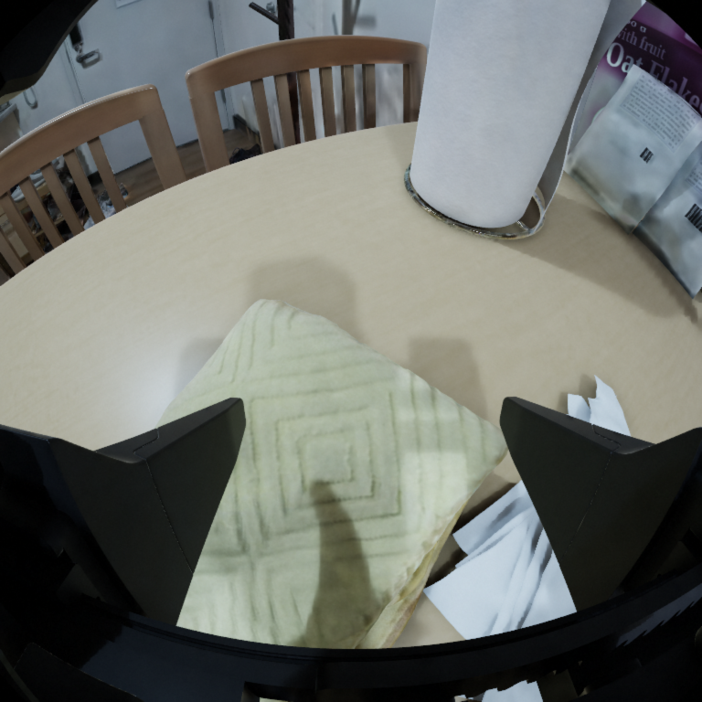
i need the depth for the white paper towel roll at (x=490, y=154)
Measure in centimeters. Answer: 22.6 cm
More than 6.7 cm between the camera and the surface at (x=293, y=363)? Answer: yep
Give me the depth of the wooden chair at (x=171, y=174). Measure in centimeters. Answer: 45.4 cm
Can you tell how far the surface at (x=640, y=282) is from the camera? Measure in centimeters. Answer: 28.4 cm
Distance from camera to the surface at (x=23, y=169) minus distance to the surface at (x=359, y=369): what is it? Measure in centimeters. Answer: 14.9 cm
